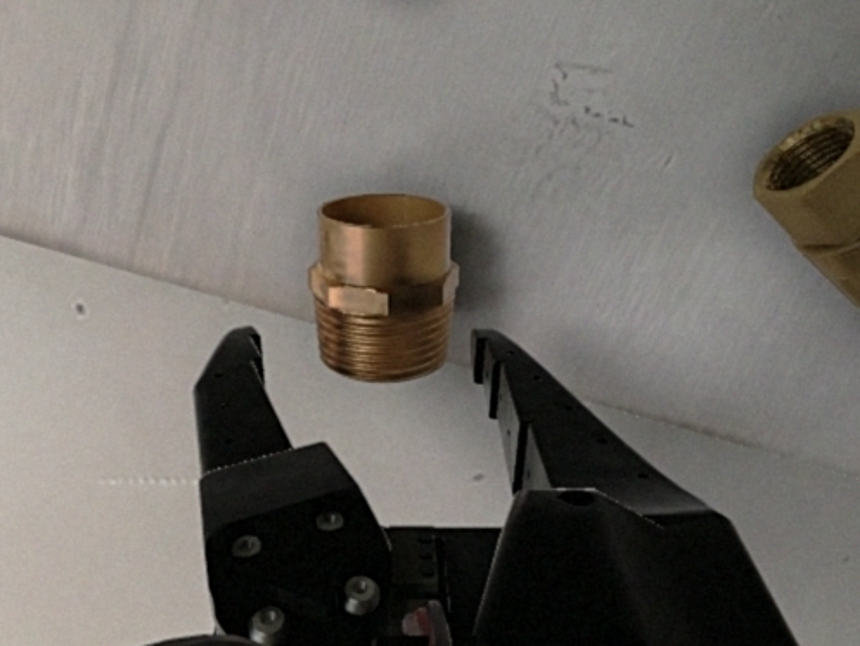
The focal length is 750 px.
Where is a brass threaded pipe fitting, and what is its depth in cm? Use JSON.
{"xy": [383, 251], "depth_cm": 16.0}
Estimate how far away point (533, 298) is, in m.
0.20
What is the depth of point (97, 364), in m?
0.22
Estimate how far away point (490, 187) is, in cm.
18.9
